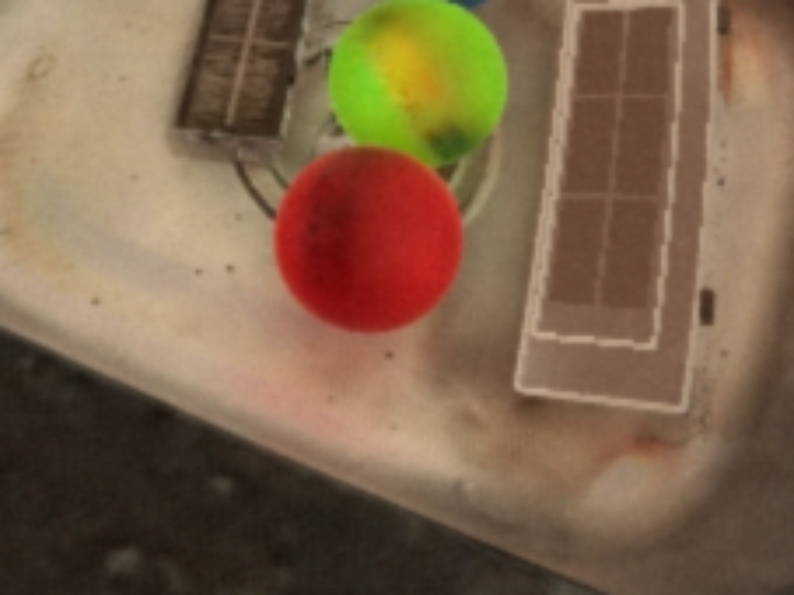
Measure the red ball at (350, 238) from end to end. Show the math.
Actual span: about 6.7 cm
Endpoints: (273, 238), (464, 238)
Span in pixels = 464 - 273 = 191 px
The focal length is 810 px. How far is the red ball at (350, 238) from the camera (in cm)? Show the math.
Distance from the camera = focal length * actual span / span in pixels = 810 * 6.7 / 191 = 28.4 cm
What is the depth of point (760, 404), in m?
0.28
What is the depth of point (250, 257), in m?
0.33
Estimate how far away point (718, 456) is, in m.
0.29
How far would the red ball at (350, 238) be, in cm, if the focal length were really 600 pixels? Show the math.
Distance from the camera = focal length * actual span / span in pixels = 600 * 6.7 / 191 = 21.0 cm
